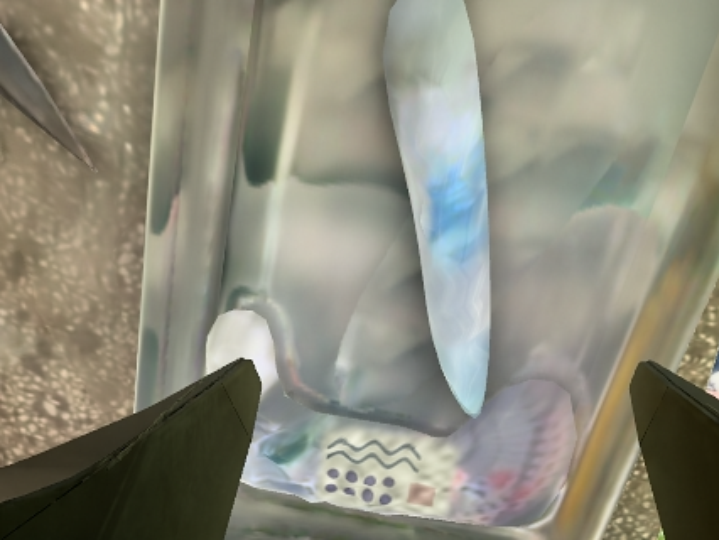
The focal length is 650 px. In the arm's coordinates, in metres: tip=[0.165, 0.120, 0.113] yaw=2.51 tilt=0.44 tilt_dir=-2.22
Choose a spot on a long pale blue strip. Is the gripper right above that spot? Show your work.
Long pale blue strip: at (422, 63)
Where the gripper would land: (444, 222)
Offset right in the picture ≈ -0.007 m
Offset up in the picture ≈ 0.054 m
Picture right, in the arm's axes = (cos(yaw), sin(yaw)) = (cos(2.51), sin(2.51)) = (-0.807, 0.590)
Picture up, in the arm's axes = (-sin(yaw), cos(yaw)) = (-0.590, -0.807)
Move = offset right × picture right + offset up × picture up = -0.007 × (-0.807, 0.590) + 0.054 × (-0.590, -0.807) = (-0.026, -0.048) m
Goal = tip + move = (0.165, 0.120) + (-0.026, -0.048) = (0.139, 0.072) m
Distance to move = √((-0.026)² + (-0.048)²) = 0.055 m
Lined up (within 0.02 m)? 0.055 ≥ 0.02, so no
